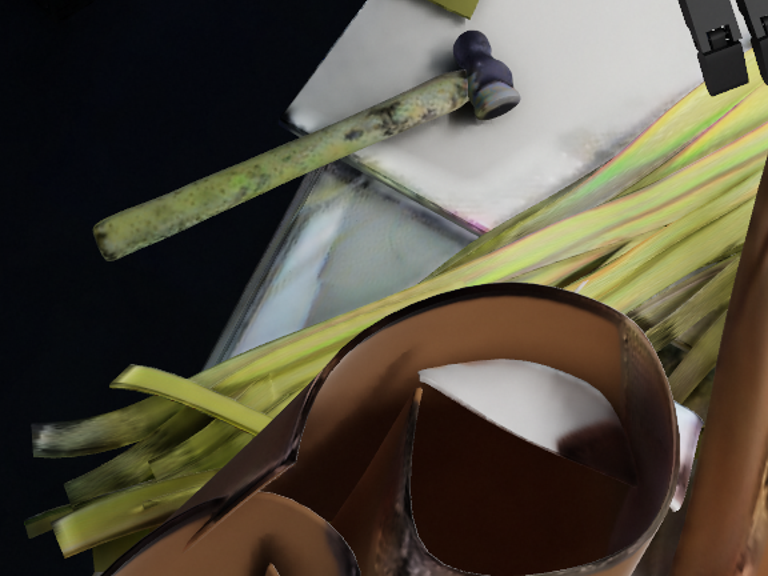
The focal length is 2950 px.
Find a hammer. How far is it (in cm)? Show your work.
Location: (135, 234)
Opposite edges: (108, 261), (503, 63)
Size in the image = sqrt((503 - 108)^2 + (261 - 63)^2) = 442 px
Actual size ≈ 28.6 cm
Distance = focal length * actual size / size in the image = 2950 * 28.6 / 442 = 190.9 cm
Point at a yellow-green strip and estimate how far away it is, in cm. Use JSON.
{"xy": [716, 167], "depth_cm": 191.8}
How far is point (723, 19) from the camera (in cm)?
167.6
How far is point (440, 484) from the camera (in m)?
1.79
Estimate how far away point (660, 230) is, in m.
1.91
